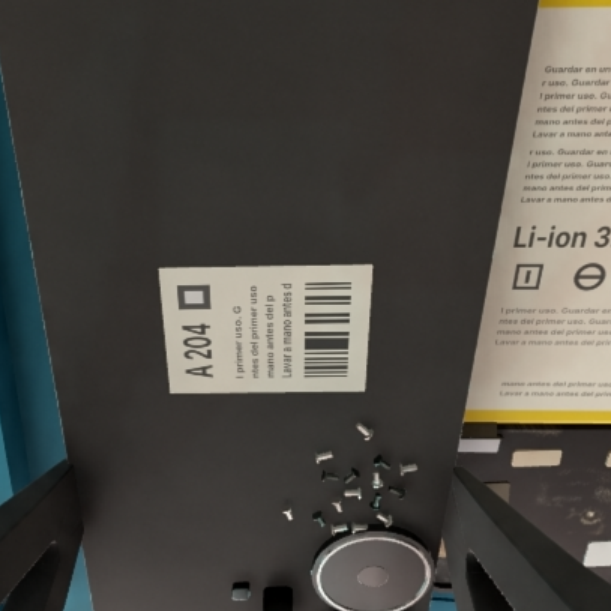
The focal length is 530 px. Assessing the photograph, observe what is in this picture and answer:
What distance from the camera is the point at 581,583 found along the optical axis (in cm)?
7.4

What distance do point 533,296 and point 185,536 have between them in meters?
0.085

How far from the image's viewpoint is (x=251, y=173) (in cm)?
7.7

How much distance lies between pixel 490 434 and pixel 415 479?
0.028 meters

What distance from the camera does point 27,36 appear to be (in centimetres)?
6.6

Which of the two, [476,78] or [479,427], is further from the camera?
[479,427]

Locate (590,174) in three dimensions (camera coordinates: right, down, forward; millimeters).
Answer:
(51, -24, 98)

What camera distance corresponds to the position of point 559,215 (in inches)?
4.02

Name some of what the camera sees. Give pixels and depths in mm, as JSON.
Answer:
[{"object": "black phone back cover", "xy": [260, 224], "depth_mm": 81}]

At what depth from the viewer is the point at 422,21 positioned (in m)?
0.069

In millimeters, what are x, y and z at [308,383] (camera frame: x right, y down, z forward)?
(0, 13, 95)

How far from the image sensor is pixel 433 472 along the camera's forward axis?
0.106 meters

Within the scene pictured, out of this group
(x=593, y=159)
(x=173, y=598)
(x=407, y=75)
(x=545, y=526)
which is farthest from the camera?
(x=545, y=526)

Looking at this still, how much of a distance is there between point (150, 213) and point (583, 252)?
81mm

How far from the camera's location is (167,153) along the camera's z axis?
0.075 meters

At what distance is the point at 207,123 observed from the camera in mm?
73

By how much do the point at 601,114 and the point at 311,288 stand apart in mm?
59

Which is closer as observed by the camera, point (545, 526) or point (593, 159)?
point (593, 159)
